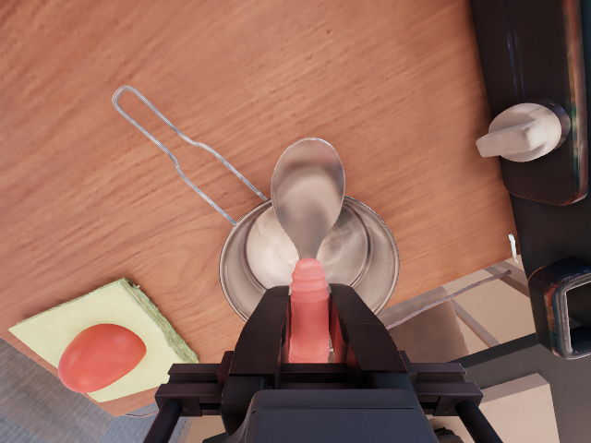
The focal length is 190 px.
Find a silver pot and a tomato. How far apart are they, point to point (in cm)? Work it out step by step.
Silver pot: at (271, 257), depth ≈ 13.6 cm
Tomato: at (90, 371), depth ≈ 13.3 cm
Difference in the image plane ≈ 14.6 cm
Depth difference = 13.6 − 13.3 = 0.3 cm
Distance = √(difference in the image plane² + depth difference²) = √(14.6² + 0.3²) = 14.6 cm
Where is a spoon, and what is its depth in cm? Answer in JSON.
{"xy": [315, 175], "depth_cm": 8.2}
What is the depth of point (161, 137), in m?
0.112
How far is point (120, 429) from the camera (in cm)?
30.5
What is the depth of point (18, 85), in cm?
10.4
